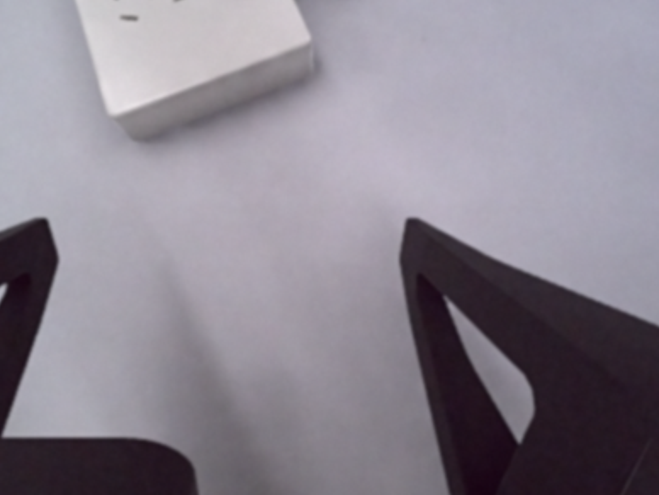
distance from camera to the surface at (160,233)? Write numbers in words.
nineteen centimetres
For the surface at (282,364) and the surface at (423,317), whose distance to the camera is larger?
the surface at (282,364)
What's the camera depth reading for the white power strip at pixel (153,33)? Write numbers in words.
eighteen centimetres
What depth would a depth sensor at the camera report for the surface at (7,434)? Write numbers in words.
eighteen centimetres
